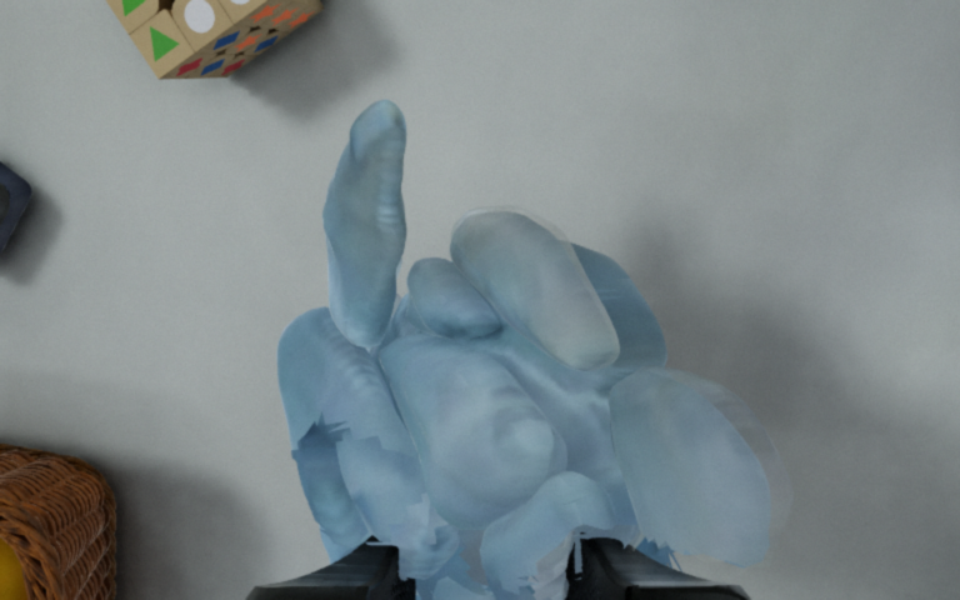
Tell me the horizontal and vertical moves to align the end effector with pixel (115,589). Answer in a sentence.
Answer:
Aligning the claw with pixel (115,589) in the end effector's frame takes 0.218 metres left and 0.131 metres down.
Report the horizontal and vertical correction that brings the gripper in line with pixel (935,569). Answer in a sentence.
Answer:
Getting the TCP in line with pixel (935,569) takes 0.221 metres right and 0.084 metres down.
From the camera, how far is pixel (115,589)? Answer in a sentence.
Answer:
The scene depth at pixel (115,589) is 0.420 metres.
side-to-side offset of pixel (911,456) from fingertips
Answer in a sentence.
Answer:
The lateral move that lines the hand up with pixel (911,456) is 0.199 metres right.
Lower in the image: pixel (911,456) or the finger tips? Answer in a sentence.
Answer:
In the image, the finger tips appear lower than pixel (911,456).
